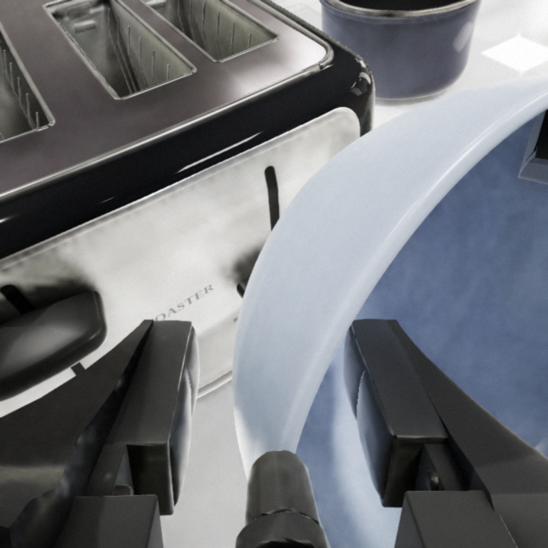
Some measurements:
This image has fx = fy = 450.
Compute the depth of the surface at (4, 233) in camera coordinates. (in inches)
6 inches.
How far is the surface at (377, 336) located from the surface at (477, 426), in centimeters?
3 centimeters.
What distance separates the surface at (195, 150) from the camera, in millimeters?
170 millimeters.
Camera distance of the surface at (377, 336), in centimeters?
12 centimeters.
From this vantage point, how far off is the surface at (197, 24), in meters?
0.30 meters.
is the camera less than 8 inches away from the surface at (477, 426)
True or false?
True.
